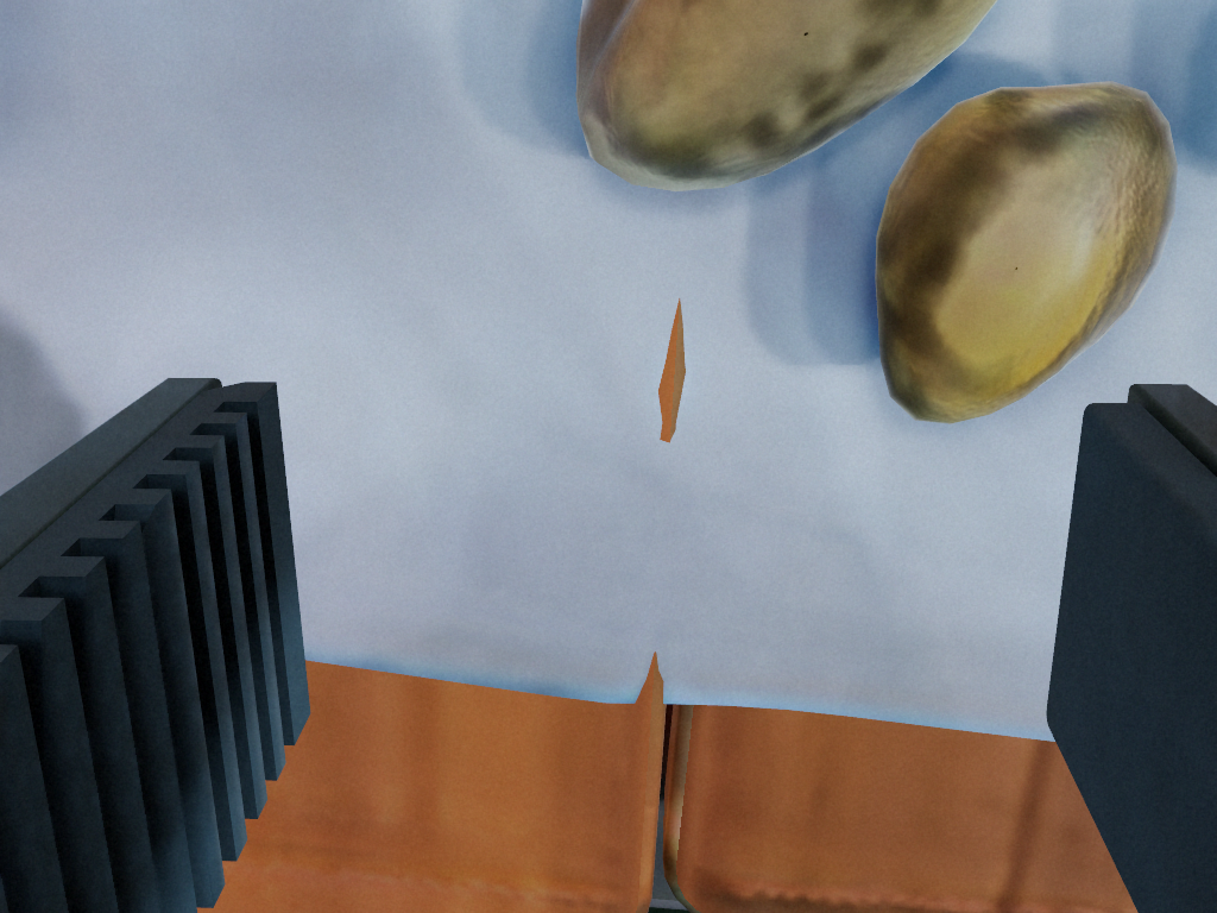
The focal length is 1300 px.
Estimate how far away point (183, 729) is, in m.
0.067
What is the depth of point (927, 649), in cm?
21.7
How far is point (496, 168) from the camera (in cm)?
18.7
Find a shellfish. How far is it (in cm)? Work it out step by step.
Position in the image: (1044, 172)
Endpoints: (1018, 86), (1035, 388)
Apparent size = √((1035 − 1018)² + (388 − 86)²) = 302 px
Real size ≈ 3.9 cm
Distance = focal length × real size / apparent size = 1300 × 3.9 / 302 = 16.8 cm
